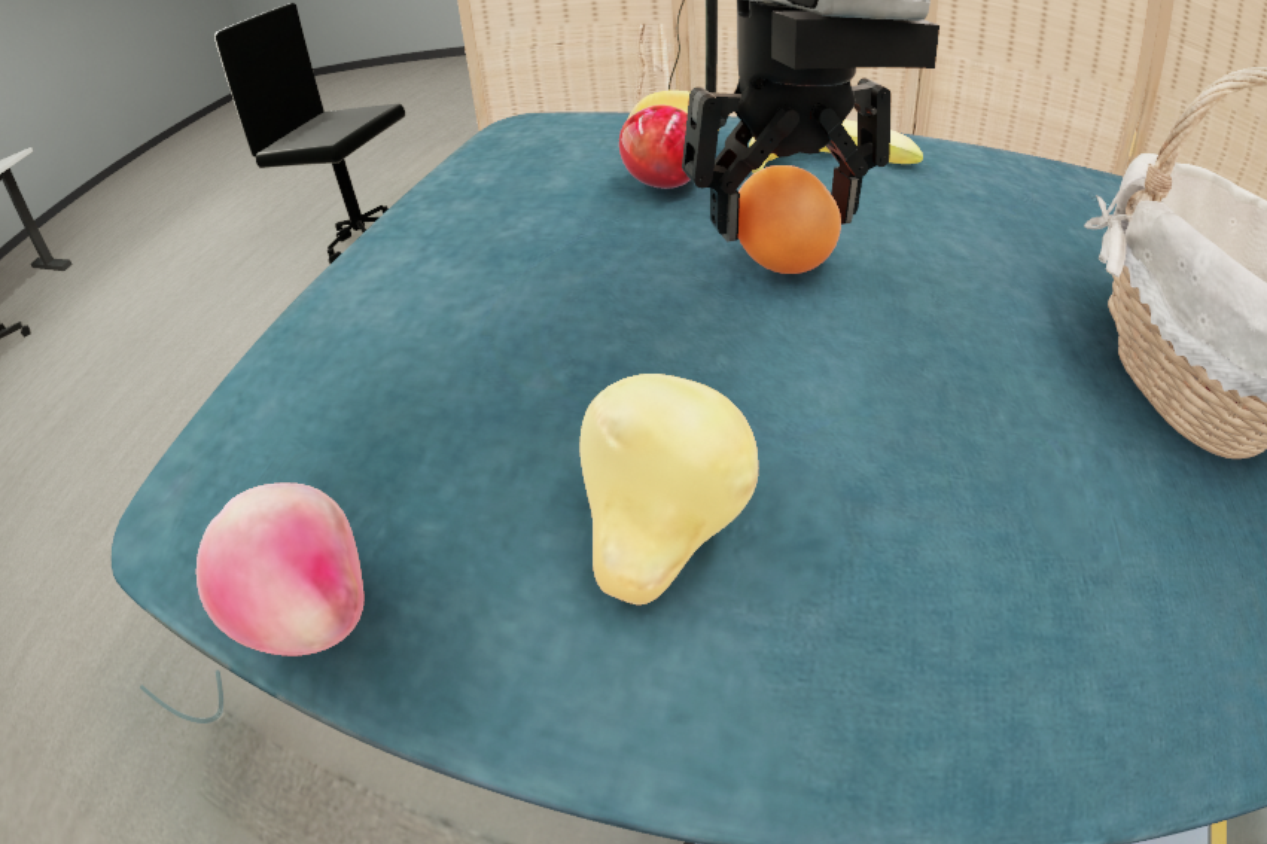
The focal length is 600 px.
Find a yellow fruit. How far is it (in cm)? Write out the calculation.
Pixel: (648, 481)
Edge pixels: (659, 373), (681, 567)
Size in the image = sqrt((681 - 659)**2 + (567 - 373)**2) = 195 px
True size ~ 7.8 cm
Depth = focal length * true size / size in the image = 600 * 7.8 / 195 = 24.0 cm
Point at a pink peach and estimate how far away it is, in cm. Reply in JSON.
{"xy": [264, 554], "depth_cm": 19.5}
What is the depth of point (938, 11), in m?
0.92
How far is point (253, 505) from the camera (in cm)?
21.0
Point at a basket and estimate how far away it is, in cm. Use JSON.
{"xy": [1249, 261], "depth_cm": 27.2}
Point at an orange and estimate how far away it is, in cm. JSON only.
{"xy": [771, 213], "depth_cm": 37.2}
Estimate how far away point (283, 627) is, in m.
0.19
